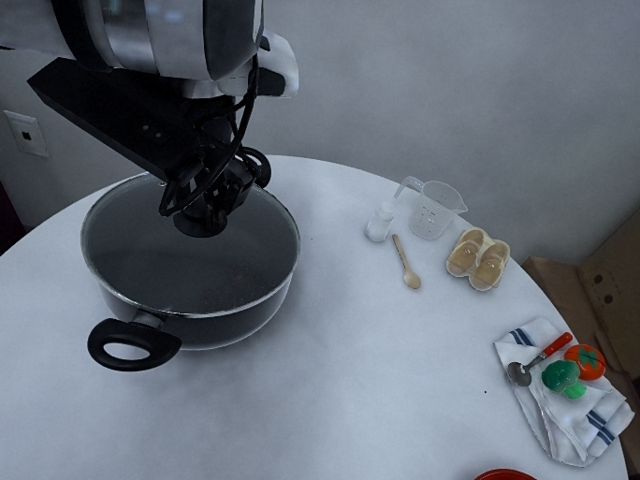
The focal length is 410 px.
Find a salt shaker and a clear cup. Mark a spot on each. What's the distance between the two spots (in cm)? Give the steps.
Salt shaker: at (379, 224), depth ~ 72.0 cm
Clear cup: at (434, 199), depth ~ 80.4 cm
Difference across the image ~ 12.6 cm
Depth difference = 80.4 - 72.0 = 8.4 cm
Straight-line distance = sqrt(difference across the image**2 + depth difference**2) = sqrt(12.6**2 + 8.4**2) = 15.1 cm
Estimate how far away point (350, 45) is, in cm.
84.9
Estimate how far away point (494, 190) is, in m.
1.10
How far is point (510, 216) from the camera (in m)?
1.17
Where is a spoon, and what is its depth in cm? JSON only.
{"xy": [563, 340], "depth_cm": 70.5}
